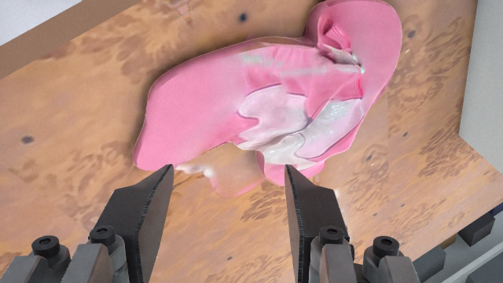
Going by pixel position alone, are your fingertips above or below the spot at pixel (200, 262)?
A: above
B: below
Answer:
A
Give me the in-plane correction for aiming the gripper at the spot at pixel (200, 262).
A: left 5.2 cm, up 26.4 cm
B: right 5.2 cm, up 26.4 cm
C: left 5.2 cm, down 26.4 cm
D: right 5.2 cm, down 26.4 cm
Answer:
C
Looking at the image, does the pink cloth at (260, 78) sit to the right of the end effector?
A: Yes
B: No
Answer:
A
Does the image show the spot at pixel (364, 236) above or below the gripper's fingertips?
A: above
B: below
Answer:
B
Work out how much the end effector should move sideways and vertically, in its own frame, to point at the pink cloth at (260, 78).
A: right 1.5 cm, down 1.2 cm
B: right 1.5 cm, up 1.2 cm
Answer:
A
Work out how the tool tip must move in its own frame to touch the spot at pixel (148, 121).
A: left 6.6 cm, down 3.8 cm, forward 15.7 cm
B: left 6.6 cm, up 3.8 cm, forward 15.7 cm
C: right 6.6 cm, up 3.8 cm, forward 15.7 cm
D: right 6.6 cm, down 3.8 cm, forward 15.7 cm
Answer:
A
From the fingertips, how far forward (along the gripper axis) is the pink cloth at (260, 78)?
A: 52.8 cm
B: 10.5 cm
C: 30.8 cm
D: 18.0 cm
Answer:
D
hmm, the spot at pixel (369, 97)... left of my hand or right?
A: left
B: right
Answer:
B
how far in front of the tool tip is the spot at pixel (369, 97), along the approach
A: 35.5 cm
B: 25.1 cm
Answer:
B
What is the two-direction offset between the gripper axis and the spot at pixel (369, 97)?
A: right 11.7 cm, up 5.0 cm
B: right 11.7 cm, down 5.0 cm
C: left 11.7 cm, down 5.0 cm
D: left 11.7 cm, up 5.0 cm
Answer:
B
